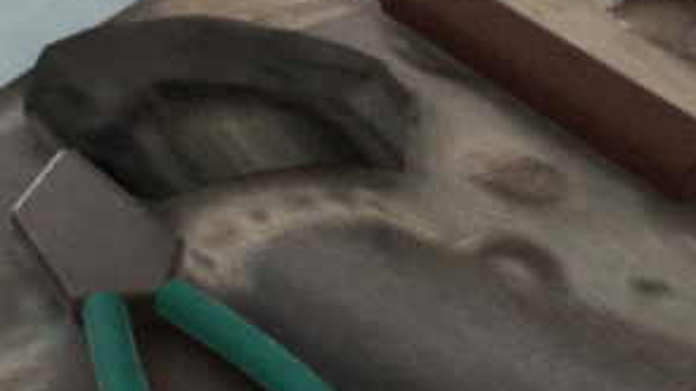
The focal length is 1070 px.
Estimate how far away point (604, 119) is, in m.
0.31
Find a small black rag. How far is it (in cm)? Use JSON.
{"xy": [204, 74], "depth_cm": 30.6}
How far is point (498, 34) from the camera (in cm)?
33.2
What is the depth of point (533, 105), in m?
0.33
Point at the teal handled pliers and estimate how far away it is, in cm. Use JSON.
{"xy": [58, 214], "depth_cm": 26.4}
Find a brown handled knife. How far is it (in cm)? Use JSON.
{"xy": [661, 129], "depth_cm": 30.2}
